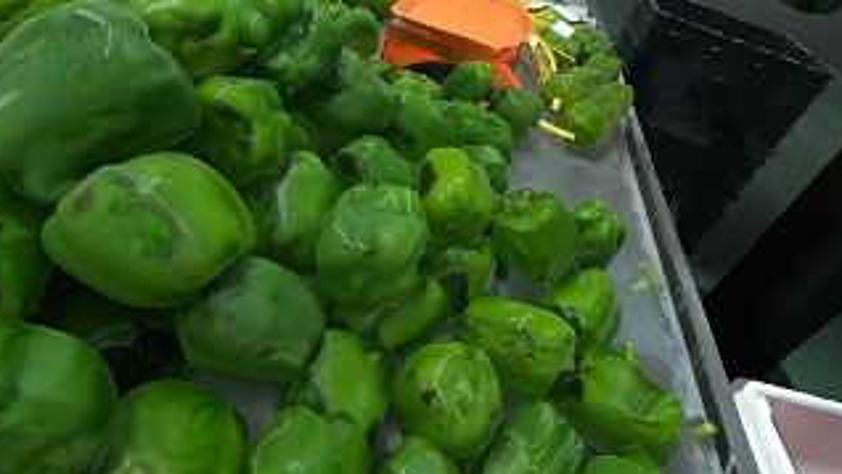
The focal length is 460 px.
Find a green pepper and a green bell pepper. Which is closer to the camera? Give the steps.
Green pepper: at (199, 218), depth ≈ 23.8 cm
Green bell pepper: at (552, 237), depth ≈ 43.1 cm
Comparison: 23.8 < 43.1
Closer to the camera: green pepper
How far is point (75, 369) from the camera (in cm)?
18.3
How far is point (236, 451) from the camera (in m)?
0.239
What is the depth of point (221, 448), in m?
0.234
